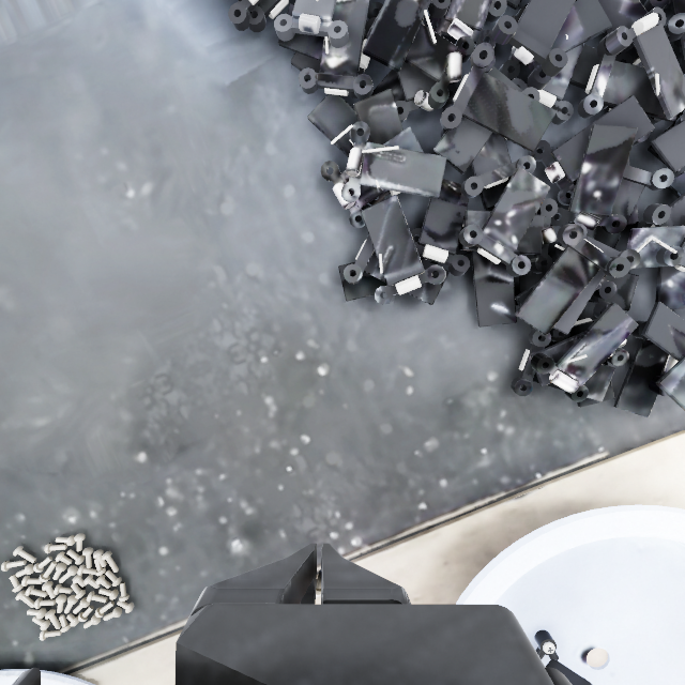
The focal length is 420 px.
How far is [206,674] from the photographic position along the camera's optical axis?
0.079m

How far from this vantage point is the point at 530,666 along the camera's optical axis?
7.3 cm

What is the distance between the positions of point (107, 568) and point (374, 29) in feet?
0.904

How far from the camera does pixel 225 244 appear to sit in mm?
197

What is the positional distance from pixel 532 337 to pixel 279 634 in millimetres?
156

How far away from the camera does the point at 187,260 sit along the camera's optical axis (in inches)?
7.76

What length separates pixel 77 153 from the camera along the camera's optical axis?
194mm

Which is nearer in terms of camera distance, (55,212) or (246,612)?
(246,612)

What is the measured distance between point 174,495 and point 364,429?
99 millimetres

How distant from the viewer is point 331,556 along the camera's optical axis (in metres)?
0.136

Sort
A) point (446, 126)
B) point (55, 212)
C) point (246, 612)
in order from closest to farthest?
point (246, 612), point (446, 126), point (55, 212)

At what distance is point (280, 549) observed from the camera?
20.7 centimetres

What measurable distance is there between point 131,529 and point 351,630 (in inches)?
6.54

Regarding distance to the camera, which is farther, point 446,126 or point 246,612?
point 446,126

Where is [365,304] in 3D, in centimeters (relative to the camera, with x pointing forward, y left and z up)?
(19.8, -1.1, 1.8)

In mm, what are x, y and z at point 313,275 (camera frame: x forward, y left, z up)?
(197, 14, 32)

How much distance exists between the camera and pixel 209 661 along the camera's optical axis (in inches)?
3.10
